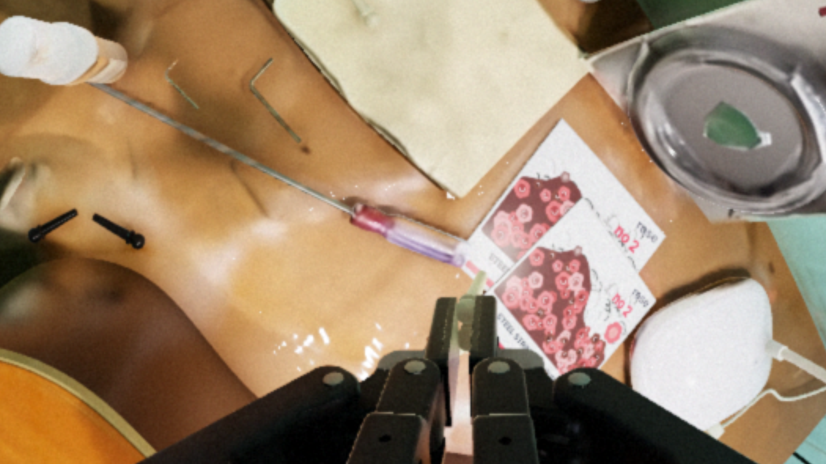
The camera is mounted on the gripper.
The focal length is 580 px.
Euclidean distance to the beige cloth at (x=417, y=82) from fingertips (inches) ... 5.1
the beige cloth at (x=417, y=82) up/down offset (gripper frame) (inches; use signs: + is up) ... 2.4
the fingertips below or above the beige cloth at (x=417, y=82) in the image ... below
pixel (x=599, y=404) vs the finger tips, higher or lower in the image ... lower
